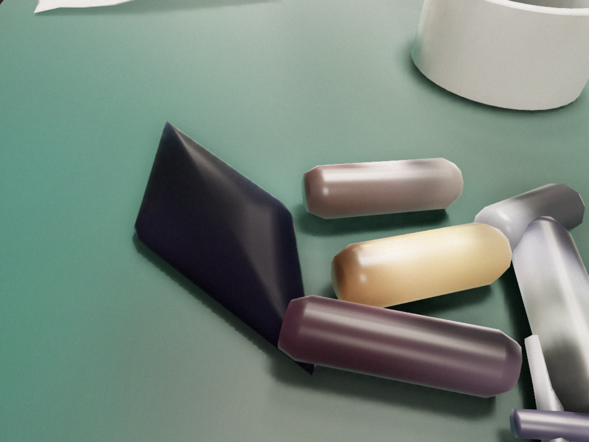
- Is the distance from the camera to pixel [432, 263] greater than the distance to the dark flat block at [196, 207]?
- No.
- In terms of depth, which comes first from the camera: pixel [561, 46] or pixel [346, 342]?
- Pixel [346, 342].
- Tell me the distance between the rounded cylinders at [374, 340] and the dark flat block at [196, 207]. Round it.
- About 7 centimetres.
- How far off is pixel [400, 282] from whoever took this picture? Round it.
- About 13 centimetres.
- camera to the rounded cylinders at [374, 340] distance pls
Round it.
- About 11 centimetres.
